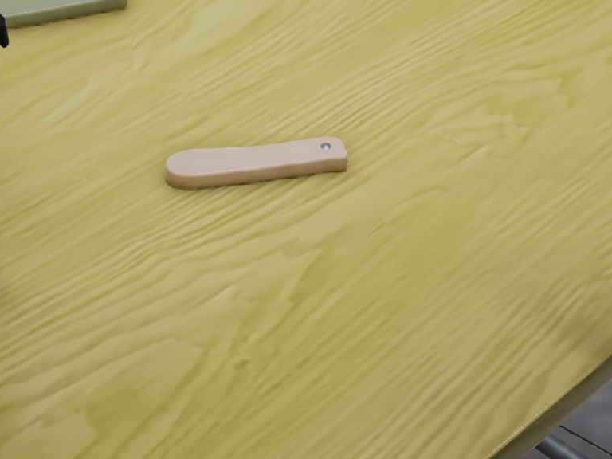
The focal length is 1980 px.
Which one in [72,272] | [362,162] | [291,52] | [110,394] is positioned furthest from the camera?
[291,52]

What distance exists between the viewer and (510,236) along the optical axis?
1.07 m

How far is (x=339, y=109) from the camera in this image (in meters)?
1.15

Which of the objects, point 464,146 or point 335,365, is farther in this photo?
point 464,146

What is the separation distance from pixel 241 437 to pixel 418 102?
27.9 centimetres

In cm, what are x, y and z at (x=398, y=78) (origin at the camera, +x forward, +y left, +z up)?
(116.8, -5.5, 8.9)

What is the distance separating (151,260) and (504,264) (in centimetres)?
18.7

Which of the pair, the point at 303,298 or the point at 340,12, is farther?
the point at 340,12

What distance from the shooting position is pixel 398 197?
108.9cm

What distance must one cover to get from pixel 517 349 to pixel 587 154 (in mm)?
163

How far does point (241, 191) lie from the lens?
1091 millimetres

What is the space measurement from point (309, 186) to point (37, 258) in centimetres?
15.6

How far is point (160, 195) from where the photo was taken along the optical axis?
1087mm

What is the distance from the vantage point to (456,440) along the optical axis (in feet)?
3.14

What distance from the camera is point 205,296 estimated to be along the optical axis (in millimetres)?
1028

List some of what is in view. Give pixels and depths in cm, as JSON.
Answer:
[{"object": "pink folding knife", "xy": [179, 168], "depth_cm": 108.8}]

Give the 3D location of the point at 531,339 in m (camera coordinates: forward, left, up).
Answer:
(1.008, -0.115, -0.056)

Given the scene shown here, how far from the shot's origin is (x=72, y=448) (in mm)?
949
